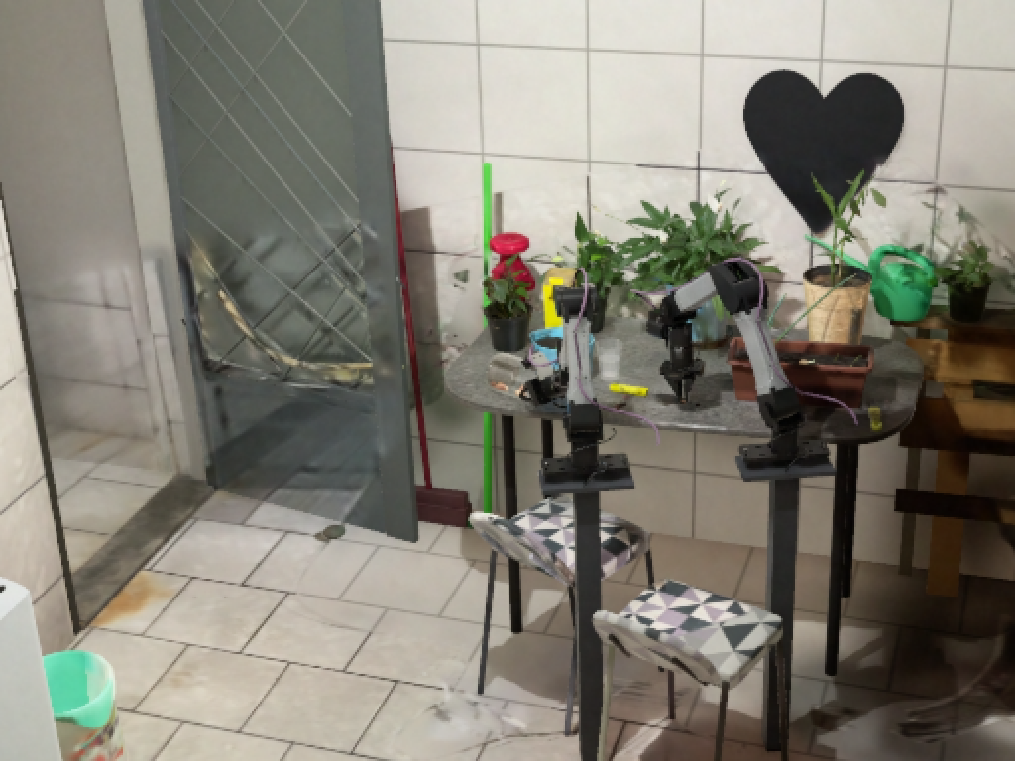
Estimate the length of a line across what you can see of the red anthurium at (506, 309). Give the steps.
Physical size ≈ 13.4 cm
Edge pixels: (484, 311), (533, 308)
Apparent size = √((533 − 484)² + (311 − 308)²) = 49 px
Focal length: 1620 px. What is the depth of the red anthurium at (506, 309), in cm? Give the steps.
Depth = focal length × physical size / apparent size = 1620 × 13.4 / 49 = 443.0 cm
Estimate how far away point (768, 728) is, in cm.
398.7
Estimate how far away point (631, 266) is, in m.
4.414
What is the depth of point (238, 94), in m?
4.635
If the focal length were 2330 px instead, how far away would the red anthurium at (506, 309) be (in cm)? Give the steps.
Depth = focal length × physical size / apparent size = 2330 × 13.4 / 49 = 637.2 cm
